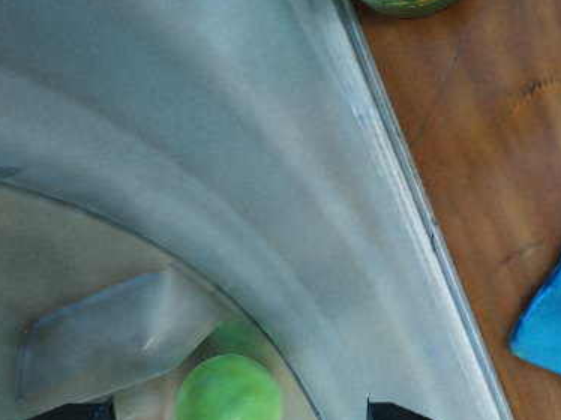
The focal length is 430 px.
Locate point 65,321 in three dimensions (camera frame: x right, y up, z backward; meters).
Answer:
(-0.069, -0.038, -0.140)

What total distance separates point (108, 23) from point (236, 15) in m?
0.038

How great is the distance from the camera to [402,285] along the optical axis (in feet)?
0.501

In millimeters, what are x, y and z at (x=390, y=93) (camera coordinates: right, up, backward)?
(53, 51, -213)

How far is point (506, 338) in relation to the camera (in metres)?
0.214

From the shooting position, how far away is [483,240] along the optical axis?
209 millimetres

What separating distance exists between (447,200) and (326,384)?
116mm

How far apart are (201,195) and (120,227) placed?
0.022 m

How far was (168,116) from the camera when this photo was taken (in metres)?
0.104

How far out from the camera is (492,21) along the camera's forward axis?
7.51 inches

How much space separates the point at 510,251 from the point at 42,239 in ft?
0.644

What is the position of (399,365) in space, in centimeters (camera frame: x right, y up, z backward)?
(4.4, -5.8, -14.9)

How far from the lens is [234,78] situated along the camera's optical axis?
0.102 m

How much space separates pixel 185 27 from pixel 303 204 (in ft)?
0.180

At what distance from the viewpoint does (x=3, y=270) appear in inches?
4.90

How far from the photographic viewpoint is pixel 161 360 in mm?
122

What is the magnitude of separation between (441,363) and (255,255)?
91 millimetres

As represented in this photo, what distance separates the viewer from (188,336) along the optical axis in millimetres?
127
